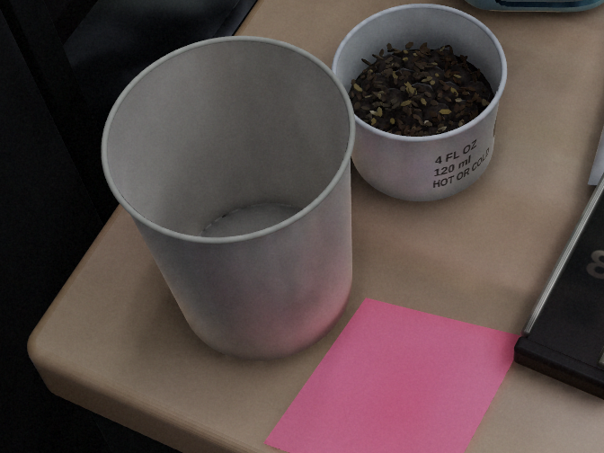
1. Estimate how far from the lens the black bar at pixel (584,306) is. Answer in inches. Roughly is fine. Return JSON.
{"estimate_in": 24}
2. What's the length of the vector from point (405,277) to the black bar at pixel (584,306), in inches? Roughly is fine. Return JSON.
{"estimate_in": 3}
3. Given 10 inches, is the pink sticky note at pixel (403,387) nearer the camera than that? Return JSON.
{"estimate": false}
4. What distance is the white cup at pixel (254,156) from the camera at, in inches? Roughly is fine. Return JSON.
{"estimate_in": 25}
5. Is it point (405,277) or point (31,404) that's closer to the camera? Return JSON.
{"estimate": "point (405,277)"}
